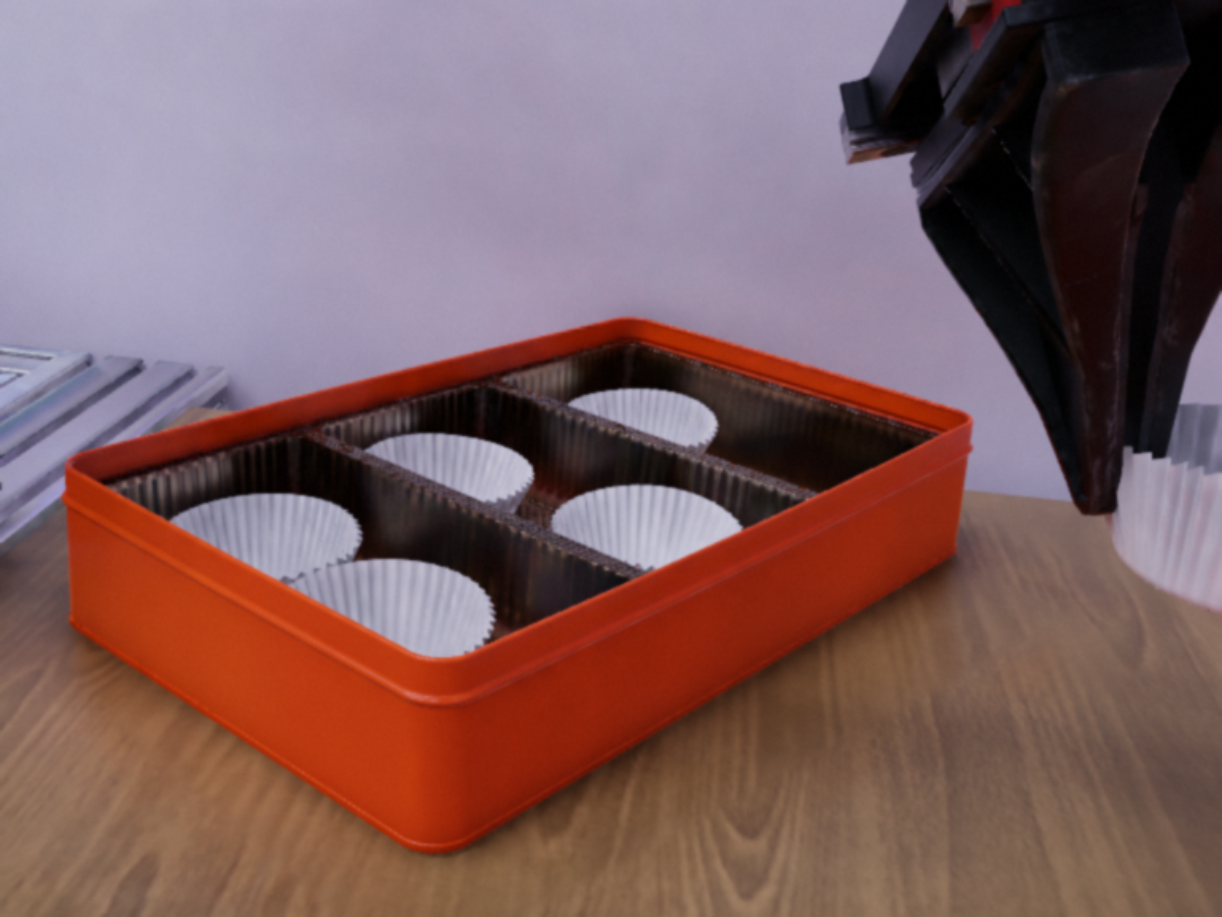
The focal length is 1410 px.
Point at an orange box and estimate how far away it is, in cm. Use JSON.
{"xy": [288, 663], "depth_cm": 42.0}
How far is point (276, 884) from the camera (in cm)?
38.4
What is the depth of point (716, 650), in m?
0.482
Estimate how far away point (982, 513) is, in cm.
66.6
